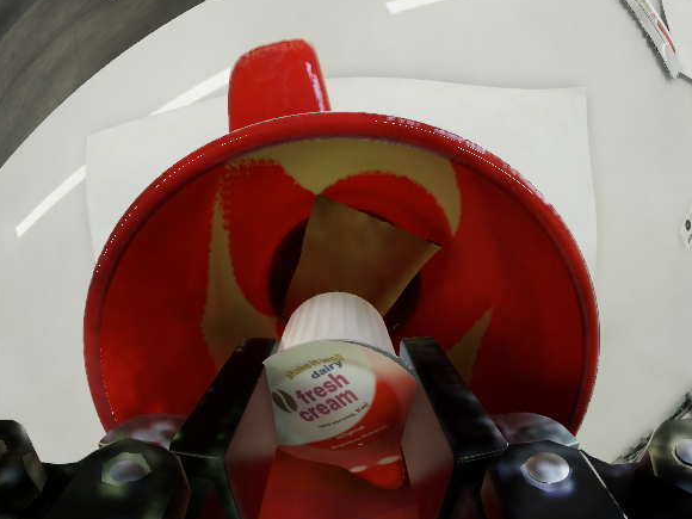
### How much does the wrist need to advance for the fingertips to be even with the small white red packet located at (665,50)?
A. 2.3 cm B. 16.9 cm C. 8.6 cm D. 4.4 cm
C.

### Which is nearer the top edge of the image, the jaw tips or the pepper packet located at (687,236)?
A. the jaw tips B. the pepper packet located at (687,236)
B.

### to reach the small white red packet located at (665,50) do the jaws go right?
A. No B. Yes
B.

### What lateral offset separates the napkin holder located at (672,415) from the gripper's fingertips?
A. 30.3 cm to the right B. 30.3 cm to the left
A.

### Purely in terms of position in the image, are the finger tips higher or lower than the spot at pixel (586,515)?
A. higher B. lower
A.

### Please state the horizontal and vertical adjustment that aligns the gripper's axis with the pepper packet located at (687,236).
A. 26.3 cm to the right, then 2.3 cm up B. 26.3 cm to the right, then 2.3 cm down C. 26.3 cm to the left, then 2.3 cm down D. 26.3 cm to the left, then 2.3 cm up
A.

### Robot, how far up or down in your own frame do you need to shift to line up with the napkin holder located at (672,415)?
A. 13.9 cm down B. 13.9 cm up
A.

